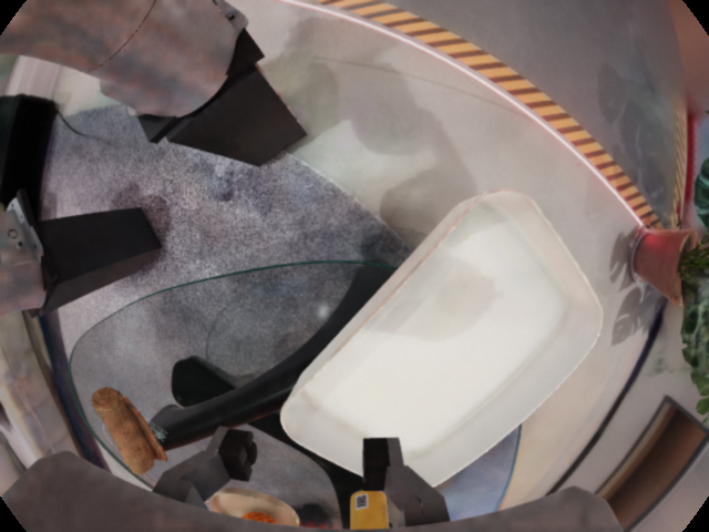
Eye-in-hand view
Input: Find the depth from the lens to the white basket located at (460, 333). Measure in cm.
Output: Approx. 33.7 centimetres
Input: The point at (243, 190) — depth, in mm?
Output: Approx. 665 millimetres
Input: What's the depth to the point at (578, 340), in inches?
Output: Approx. 11.4 inches
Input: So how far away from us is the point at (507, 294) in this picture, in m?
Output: Approx. 0.326 metres
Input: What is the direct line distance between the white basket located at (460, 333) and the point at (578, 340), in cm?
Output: Approx. 16.7 centimetres
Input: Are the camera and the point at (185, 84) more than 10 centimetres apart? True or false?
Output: True
